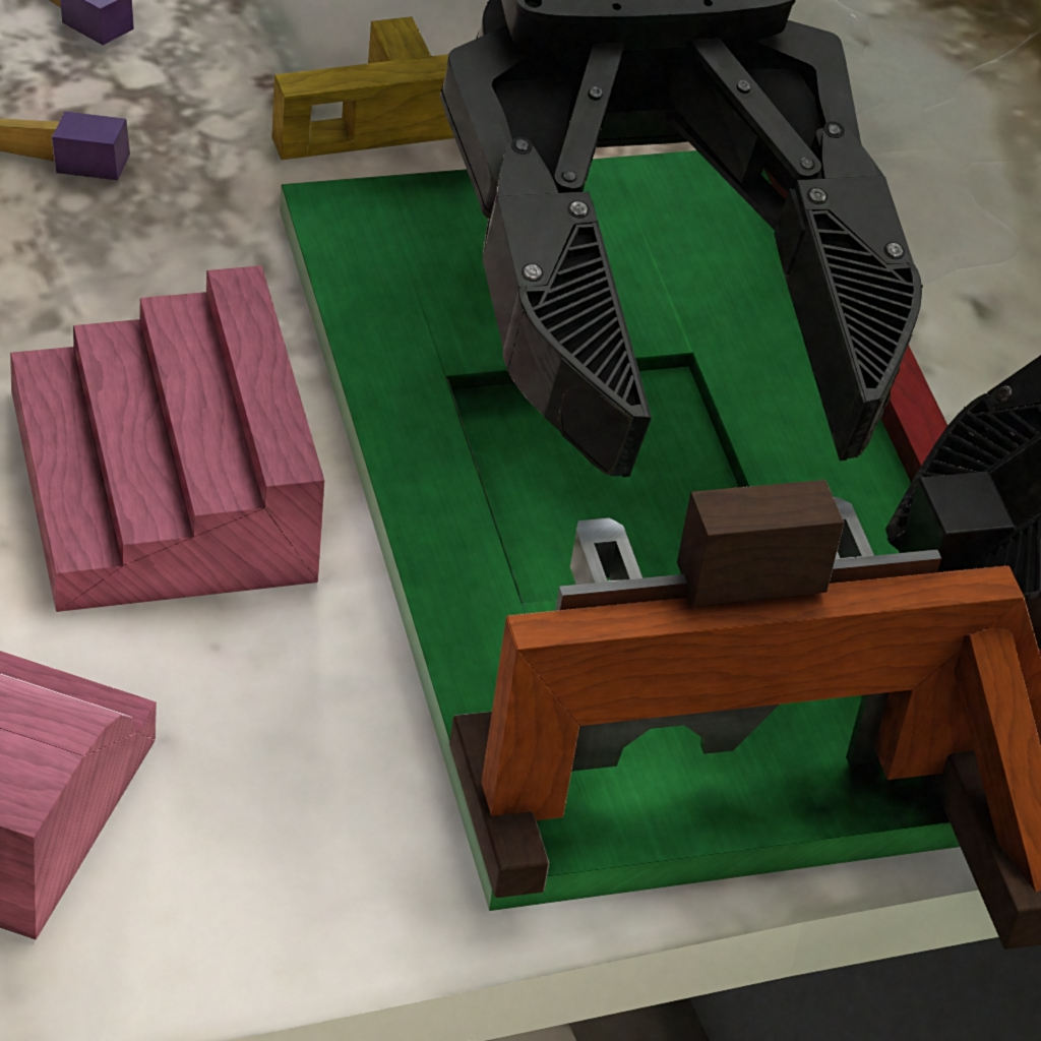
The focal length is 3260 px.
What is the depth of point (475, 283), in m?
0.97
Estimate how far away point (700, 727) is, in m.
0.82
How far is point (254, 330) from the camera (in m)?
0.91
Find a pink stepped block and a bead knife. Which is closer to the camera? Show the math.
Pink stepped block: at (133, 473), depth ≈ 88.5 cm
Bead knife: at (756, 556), depth ≈ 77.0 cm
Depths: 77.0 < 88.5
Closer: bead knife
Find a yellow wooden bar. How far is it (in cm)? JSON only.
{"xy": [404, 69], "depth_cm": 102.4}
